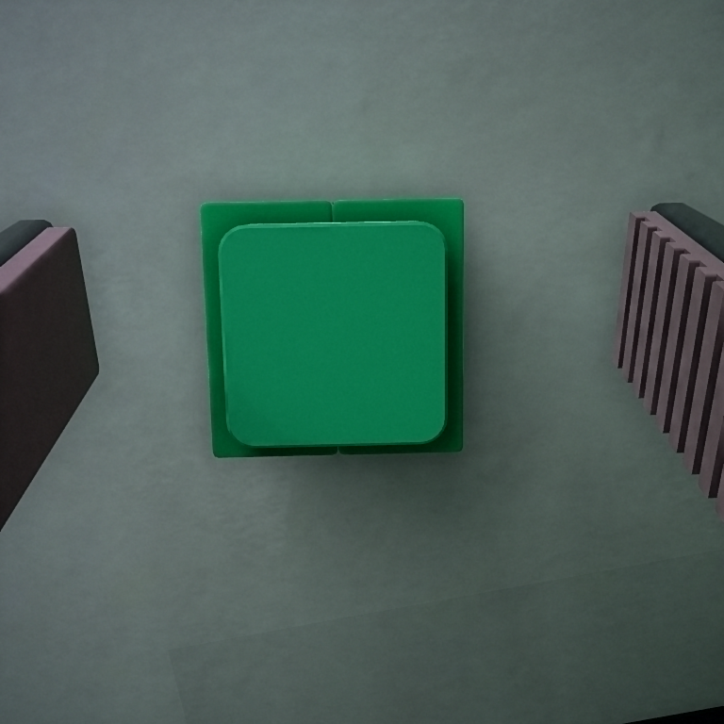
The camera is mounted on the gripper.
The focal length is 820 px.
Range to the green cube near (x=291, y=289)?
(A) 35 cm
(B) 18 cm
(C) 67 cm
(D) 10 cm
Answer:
D
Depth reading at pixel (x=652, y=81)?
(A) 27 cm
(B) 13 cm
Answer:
B
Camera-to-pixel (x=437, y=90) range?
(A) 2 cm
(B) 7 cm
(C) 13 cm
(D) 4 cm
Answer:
C
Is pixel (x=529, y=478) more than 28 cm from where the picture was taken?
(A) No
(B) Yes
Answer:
A
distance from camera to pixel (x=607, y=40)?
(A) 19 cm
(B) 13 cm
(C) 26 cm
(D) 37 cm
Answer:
B
